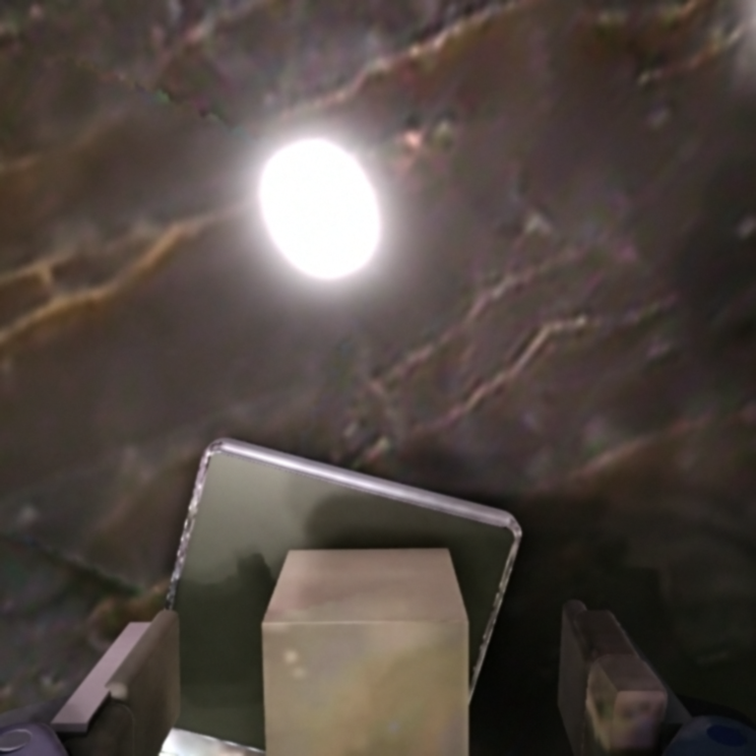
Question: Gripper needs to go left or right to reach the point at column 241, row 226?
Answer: left

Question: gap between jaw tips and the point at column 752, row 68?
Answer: 20.7 cm

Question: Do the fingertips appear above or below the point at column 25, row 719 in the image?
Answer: above

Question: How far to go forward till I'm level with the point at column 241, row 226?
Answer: 7.7 cm

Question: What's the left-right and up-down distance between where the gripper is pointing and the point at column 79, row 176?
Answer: left: 9.4 cm, up: 11.6 cm

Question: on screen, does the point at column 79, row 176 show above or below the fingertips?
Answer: above

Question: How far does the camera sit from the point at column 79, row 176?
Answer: 22.0 cm

